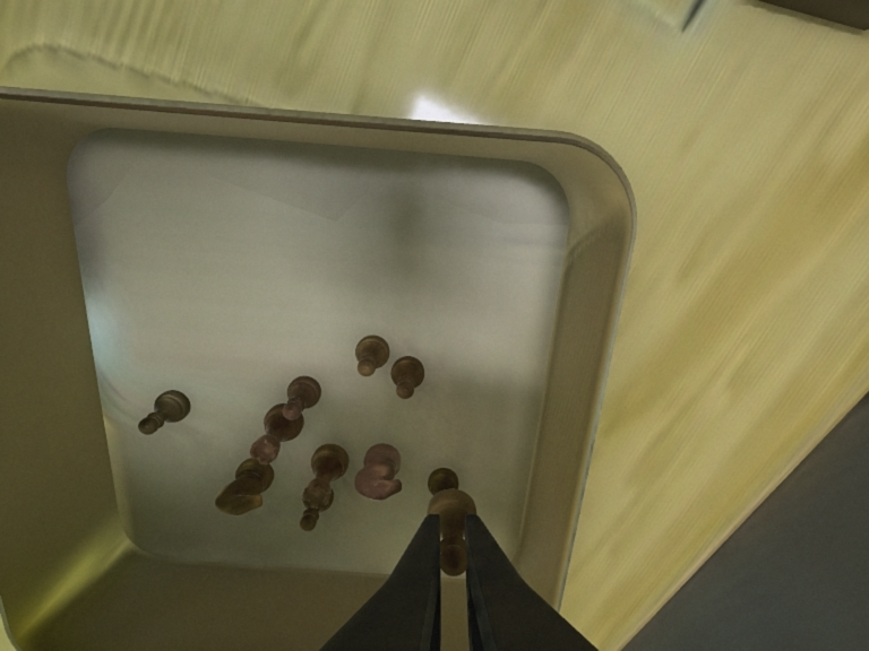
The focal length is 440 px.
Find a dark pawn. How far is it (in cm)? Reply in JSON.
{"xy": [367, 353], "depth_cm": 16.2}
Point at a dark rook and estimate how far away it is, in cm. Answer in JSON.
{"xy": [328, 457], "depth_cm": 17.8}
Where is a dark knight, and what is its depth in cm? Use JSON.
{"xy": [243, 496], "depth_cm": 16.9}
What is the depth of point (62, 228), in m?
0.156
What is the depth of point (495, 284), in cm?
16.4
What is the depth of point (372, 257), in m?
0.162
